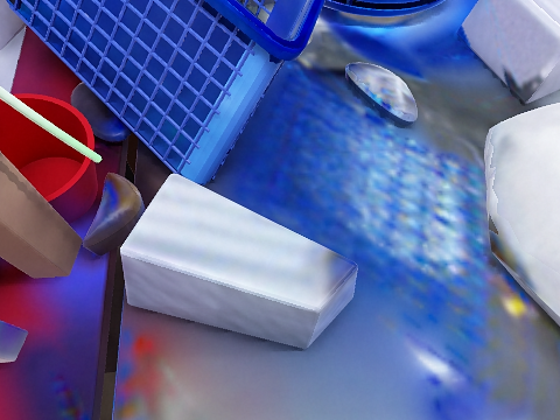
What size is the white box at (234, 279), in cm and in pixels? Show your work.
Actual span ≈ 13.8 cm
Endpoints: (133, 229), (327, 325)
Span in pixels = √((327 − 133)² + (325 − 229)²) = 216 px
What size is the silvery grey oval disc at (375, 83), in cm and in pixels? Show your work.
Actual span ≈ 8.9 cm
Endpoints: (350, 64), (417, 116)
Span in pixels = √((417 − 350)² + (116 − 64)²) = 85 px
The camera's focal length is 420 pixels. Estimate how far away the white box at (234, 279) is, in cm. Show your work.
Depth = focal length × actual span / span in pixels = 420 × 13.8 / 216 = 26.8 cm
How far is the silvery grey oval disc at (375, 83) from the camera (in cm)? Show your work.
Depth = focal length × actual span / span in pixels = 420 × 8.9 / 85 = 44.0 cm
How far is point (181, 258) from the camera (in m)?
0.248
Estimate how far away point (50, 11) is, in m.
0.342
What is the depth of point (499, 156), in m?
0.381
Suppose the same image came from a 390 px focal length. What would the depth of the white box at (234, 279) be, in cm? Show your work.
Depth = focal length × actual span / span in pixels = 390 × 13.8 / 216 = 24.9 cm
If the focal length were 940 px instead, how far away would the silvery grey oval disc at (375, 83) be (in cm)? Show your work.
Depth = focal length × actual span / span in pixels = 940 × 8.9 / 85 = 98.4 cm
